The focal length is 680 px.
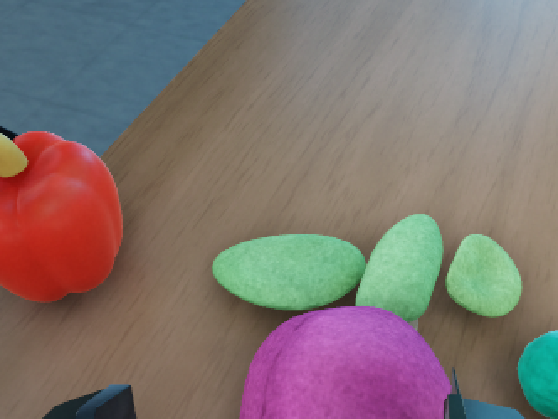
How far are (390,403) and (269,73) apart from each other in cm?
18.9

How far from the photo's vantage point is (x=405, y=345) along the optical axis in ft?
0.536

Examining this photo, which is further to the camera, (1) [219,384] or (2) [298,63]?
(2) [298,63]

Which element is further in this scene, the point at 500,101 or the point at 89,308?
the point at 500,101

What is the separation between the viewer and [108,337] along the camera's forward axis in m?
0.225

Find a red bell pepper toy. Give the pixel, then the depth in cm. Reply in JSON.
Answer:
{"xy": [69, 241], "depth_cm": 19.9}

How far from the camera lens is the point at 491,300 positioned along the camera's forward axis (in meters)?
0.196

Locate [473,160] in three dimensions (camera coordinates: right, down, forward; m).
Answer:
(0.076, -0.019, 0.259)

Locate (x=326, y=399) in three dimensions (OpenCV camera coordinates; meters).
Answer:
(0.011, 0.043, 0.154)

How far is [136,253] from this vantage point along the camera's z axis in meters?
0.247

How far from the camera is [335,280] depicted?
8.06 inches

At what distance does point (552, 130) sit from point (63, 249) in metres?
0.188

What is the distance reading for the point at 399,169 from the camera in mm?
260

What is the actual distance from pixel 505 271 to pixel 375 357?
67 millimetres

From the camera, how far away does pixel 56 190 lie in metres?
0.194

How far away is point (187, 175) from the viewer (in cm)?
27.0

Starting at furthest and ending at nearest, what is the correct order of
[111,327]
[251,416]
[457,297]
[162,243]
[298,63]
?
[298,63]
[162,243]
[111,327]
[457,297]
[251,416]

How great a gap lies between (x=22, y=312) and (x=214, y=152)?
90 mm
